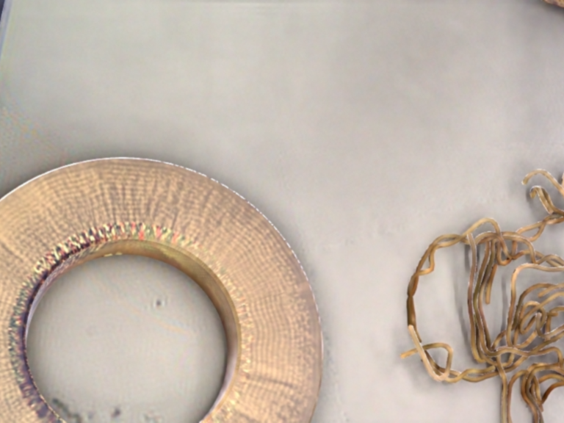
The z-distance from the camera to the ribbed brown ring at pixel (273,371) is 41.3 centimeters.
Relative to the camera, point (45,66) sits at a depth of 45.3 centimeters.
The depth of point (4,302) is 39.8 centimeters.
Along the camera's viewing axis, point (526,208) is 48.5 centimeters out.
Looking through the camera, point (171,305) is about 43.0 centimeters away.
